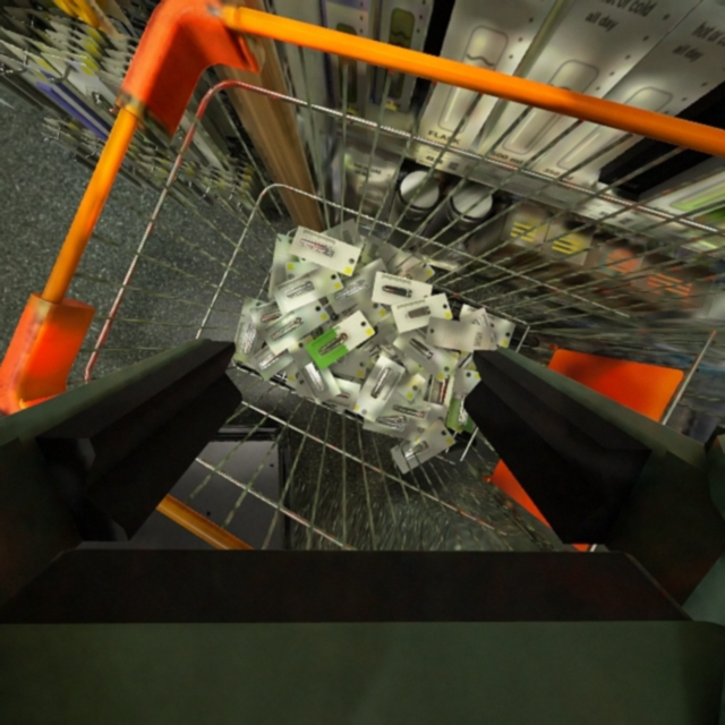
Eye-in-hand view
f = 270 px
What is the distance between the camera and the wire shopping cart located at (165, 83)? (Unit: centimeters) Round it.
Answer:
21 cm
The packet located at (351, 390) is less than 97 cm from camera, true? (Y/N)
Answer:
Y
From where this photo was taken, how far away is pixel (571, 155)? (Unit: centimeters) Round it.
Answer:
42 cm
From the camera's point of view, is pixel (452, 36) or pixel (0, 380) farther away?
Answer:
pixel (452, 36)
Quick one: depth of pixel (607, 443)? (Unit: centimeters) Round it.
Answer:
4 cm
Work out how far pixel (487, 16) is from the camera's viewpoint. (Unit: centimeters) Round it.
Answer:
28 cm
